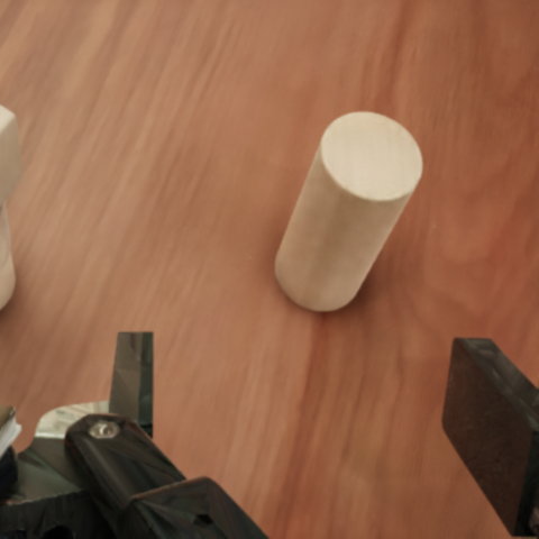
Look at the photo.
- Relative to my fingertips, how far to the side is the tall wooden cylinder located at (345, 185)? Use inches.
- 1.0 in to the right, more or less.
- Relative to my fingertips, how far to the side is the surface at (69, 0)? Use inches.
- 2.6 in to the left, more or less.
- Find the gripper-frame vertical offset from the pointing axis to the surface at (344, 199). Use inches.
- The TCP, moving up or down in gripper coordinates to center on the surface at (344, 199), needs to go 0.7 in up.
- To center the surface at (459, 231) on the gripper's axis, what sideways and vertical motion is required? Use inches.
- Move the gripper 3.3 in to the right and 0.4 in down.
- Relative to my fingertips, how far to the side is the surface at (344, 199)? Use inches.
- 1.0 in to the right, more or less.
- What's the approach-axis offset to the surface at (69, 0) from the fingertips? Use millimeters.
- It's 195 mm.
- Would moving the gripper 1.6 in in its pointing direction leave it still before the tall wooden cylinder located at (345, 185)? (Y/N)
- Y
